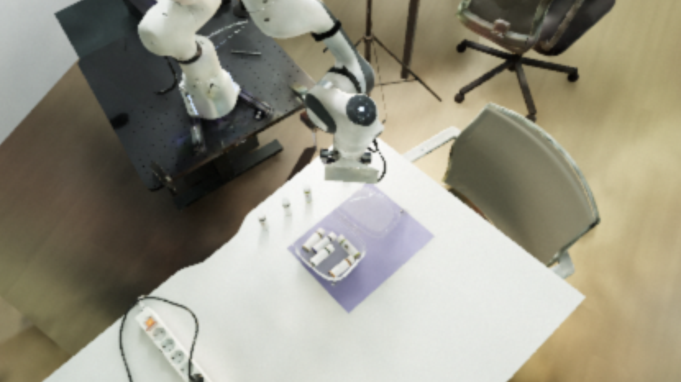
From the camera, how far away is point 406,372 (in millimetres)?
1125

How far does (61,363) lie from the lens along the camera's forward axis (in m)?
1.427

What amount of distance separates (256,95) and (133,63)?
1.670 ft

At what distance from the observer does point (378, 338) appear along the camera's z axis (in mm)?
1169

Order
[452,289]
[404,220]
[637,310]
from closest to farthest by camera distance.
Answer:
[452,289] < [404,220] < [637,310]

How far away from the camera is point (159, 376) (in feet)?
3.693

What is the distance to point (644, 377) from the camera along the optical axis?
71.08 inches

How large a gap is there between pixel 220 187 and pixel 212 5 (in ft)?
3.999

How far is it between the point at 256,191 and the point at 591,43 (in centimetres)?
194.0

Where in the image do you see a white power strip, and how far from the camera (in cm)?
(171,350), 113.5 cm

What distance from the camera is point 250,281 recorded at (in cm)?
125.5

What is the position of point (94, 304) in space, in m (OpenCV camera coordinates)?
(-1.148, 0.526, 1.991)

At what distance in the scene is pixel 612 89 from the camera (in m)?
2.509

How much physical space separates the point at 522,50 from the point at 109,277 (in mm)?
2078

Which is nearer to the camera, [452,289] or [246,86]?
[452,289]

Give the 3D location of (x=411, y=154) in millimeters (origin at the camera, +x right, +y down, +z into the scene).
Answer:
(223, -114, 1550)

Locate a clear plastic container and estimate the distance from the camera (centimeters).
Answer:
(361,215), 130.4 centimeters

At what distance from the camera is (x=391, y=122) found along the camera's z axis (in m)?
2.461
